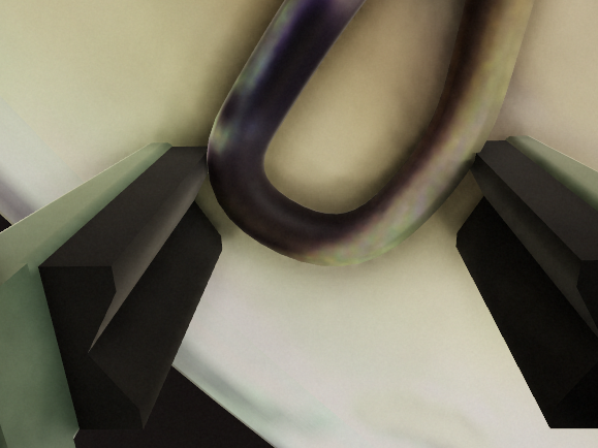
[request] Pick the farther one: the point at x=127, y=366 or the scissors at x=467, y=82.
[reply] scissors at x=467, y=82
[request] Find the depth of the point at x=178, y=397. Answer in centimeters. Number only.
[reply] 121.3
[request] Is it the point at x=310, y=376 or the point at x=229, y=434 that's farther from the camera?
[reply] point at x=229, y=434
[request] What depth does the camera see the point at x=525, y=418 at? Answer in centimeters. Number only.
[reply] 12.6
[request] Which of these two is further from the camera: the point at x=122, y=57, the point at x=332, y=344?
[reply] point at x=332, y=344
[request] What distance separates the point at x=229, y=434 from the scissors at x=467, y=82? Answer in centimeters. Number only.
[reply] 129.3
